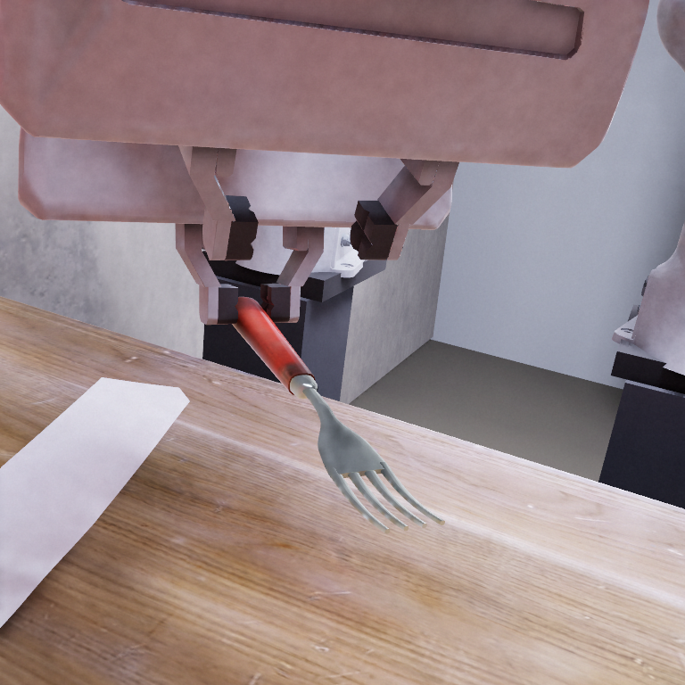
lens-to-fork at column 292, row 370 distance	298 millimetres
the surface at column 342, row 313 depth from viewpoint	989 millimetres
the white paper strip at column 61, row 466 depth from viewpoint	485 millimetres
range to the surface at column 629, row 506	522 millimetres
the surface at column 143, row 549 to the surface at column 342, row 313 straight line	602 millimetres
